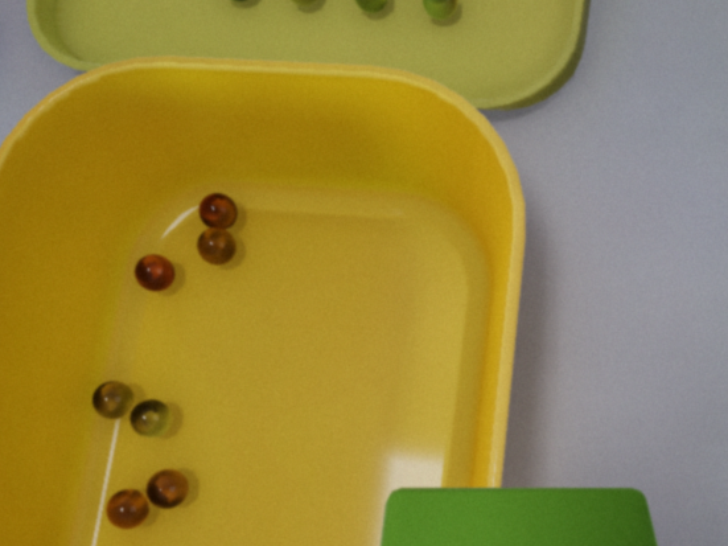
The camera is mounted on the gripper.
What's the depth to the spot at pixel column 432, row 150?

0.235 m

At what distance from the camera does the spot at pixel column 317, row 210 appear?

0.274 m

At what distance from the camera does the spot at pixel column 48, row 538 appear?

0.245 m

Say the depth of the spot at pixel column 32, row 529.

0.239 m

Camera-to-spot at pixel column 312, row 233 range?

0.272 m

How far is the spot at pixel column 416, row 341 from where the picture was taken?

0.250 m

